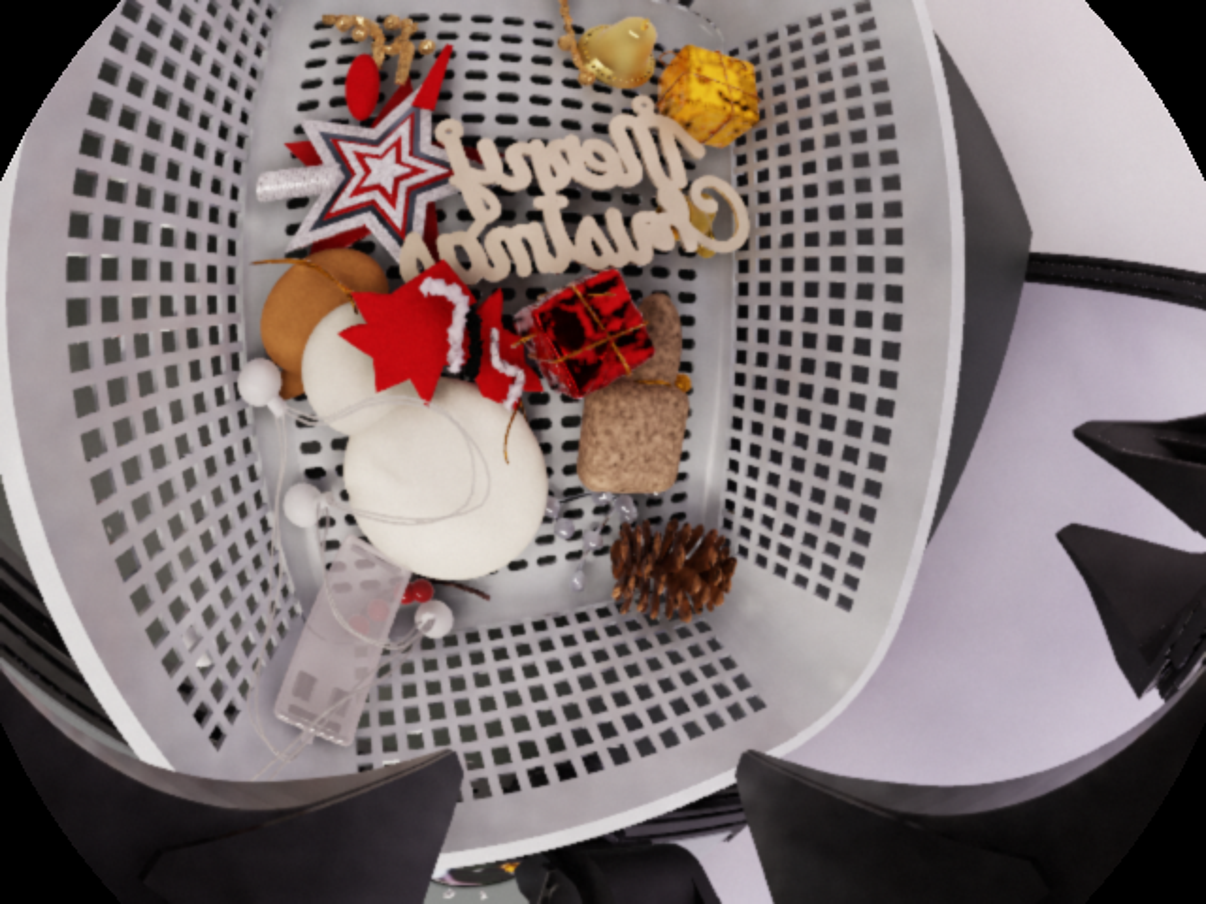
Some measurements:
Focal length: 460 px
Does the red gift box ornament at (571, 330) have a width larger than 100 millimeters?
No.

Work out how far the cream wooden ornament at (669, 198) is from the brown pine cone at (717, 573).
150 millimeters.

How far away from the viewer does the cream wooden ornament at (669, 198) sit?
155 millimeters.

